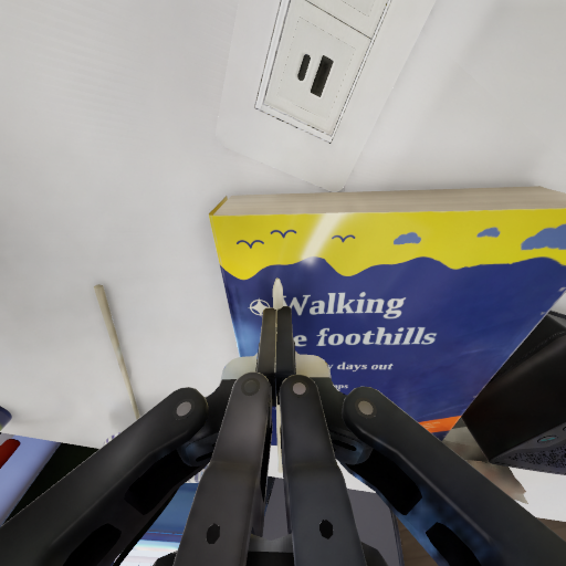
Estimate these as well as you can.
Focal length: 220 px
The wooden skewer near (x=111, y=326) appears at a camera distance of 7.5 inches.
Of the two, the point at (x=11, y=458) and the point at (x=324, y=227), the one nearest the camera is the point at (x=324, y=227).
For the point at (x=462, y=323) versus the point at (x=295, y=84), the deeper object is the point at (x=462, y=323).
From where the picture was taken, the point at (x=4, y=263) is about 6.4 inches away.
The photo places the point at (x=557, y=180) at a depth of 5.2 inches.
